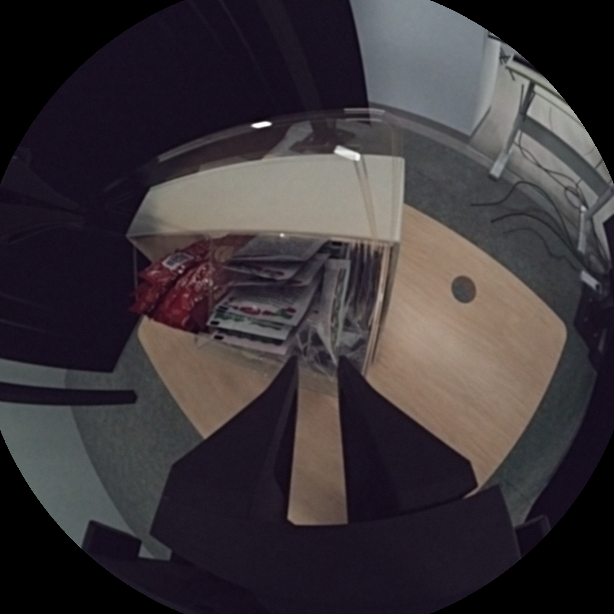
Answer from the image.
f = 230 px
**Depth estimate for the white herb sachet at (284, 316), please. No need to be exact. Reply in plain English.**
0.16m, roughly.

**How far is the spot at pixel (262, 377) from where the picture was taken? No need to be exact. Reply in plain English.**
I'd say 0.37m.

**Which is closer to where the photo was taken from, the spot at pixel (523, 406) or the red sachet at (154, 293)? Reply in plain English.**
The red sachet at (154, 293), it seems.

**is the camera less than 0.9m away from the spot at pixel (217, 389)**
Yes

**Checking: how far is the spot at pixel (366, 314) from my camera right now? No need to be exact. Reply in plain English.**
Its depth is about 0.17m.

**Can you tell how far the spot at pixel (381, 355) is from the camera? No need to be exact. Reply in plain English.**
0.33m, roughly.

